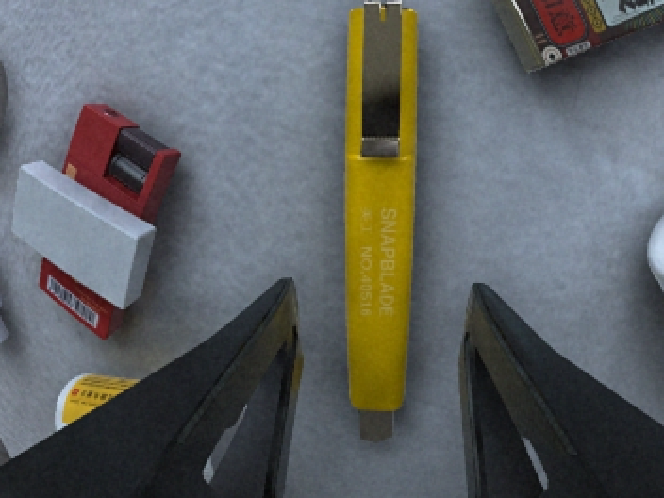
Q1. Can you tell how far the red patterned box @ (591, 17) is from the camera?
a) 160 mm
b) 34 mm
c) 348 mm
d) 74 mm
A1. d

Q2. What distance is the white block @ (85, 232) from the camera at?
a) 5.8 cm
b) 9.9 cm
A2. b

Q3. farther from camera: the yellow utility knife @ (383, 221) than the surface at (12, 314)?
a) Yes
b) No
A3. b

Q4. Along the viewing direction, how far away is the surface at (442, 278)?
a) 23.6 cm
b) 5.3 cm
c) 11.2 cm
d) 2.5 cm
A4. c

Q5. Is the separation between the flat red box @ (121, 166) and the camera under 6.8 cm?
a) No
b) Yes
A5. a

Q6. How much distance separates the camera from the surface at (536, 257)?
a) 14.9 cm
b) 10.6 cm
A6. b

